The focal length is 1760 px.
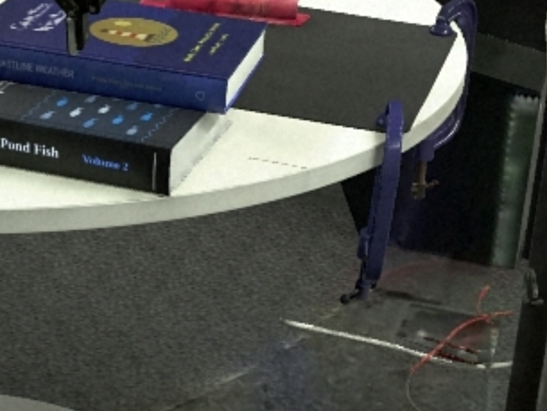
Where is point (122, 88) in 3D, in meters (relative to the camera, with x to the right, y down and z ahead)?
(-0.138, -0.107, 1.610)

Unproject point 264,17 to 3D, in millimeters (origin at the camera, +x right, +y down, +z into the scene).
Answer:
(-10, -218, 2027)

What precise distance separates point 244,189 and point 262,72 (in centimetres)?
30.4

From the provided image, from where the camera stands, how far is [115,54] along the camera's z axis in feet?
5.323

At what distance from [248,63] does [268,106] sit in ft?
0.281

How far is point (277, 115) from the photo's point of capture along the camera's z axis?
1.750 m

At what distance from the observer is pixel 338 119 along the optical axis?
1749mm

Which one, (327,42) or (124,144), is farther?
(327,42)

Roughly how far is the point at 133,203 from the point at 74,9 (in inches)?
7.73

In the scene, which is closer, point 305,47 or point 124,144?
point 124,144

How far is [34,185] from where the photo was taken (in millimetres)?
1538

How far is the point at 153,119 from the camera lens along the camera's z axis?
5.172 feet

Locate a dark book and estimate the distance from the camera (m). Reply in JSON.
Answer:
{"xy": [20, 113], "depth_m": 1.559}

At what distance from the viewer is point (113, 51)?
163.1 centimetres

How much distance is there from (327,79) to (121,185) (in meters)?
0.384

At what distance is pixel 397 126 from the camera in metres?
1.687

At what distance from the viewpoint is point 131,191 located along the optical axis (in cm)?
154.5
